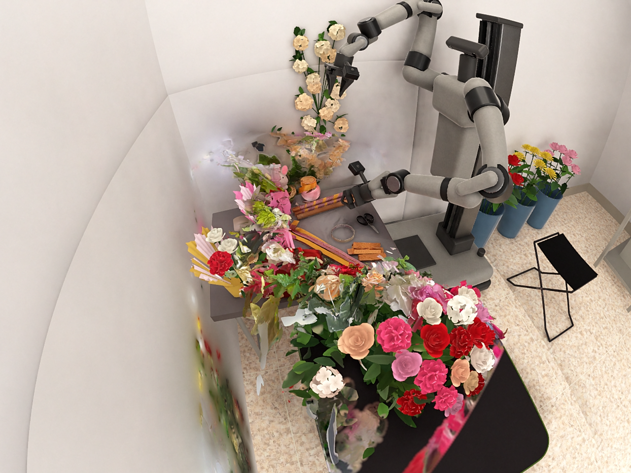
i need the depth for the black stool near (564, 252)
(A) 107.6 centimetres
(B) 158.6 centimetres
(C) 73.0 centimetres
(A)
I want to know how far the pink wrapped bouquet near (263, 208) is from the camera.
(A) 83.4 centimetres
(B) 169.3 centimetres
(A)
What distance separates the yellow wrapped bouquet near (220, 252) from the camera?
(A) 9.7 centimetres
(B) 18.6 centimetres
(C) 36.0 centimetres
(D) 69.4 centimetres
(D)
